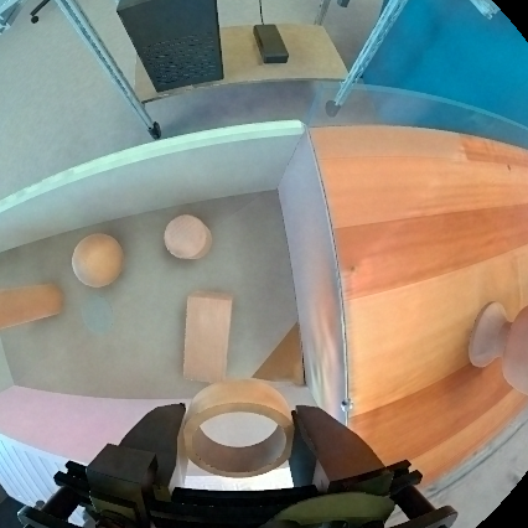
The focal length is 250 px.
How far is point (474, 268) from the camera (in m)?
0.094
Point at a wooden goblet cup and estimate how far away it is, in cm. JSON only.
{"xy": [486, 348], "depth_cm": 8.3}
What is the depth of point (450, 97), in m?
0.318
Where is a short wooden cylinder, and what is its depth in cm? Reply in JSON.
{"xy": [187, 243], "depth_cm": 16.0}
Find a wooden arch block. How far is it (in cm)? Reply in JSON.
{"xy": [207, 324], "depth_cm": 15.8}
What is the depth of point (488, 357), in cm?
8.2
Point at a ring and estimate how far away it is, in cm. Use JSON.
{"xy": [254, 457], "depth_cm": 7.6}
